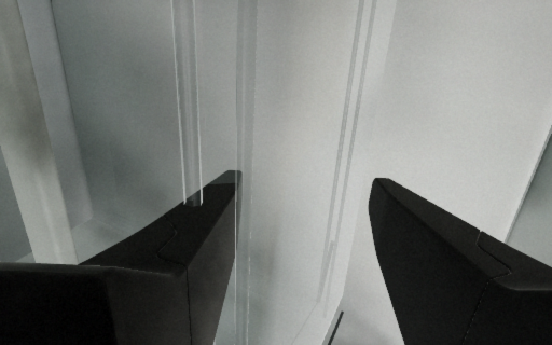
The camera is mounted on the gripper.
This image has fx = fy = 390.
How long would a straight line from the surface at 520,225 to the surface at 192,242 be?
The surface at 192,242 lies at a distance from the surface at 520,225 of about 23.7 cm.
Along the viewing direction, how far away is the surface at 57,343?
From the lens, the surface at 57,343 is about 3.8 cm away.
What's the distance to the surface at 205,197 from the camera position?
The surface at 205,197 appears at a camera distance of 8.5 cm.
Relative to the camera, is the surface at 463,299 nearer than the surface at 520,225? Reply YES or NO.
YES
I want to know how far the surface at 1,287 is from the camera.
The surface at 1,287 appears at a camera distance of 3.5 cm.
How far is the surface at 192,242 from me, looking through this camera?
The distance between the lens and the surface at 192,242 is 6.5 cm.
